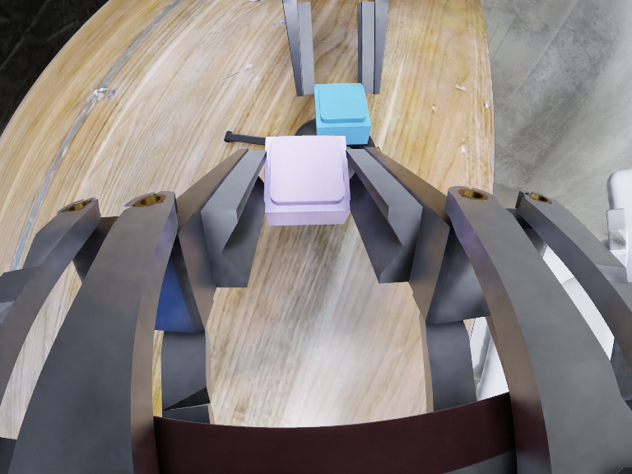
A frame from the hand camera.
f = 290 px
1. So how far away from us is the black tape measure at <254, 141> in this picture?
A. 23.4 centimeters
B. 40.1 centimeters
A. 23.4 centimeters
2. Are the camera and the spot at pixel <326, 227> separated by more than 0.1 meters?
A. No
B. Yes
B. Yes
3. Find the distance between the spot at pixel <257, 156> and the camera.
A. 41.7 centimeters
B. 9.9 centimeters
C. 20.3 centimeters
B. 9.9 centimeters
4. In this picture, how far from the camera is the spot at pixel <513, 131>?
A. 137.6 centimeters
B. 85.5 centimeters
B. 85.5 centimeters
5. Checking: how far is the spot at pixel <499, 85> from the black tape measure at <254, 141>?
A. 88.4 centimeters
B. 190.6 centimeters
A. 88.4 centimeters
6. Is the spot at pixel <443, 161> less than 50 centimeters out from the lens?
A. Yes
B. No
A. Yes
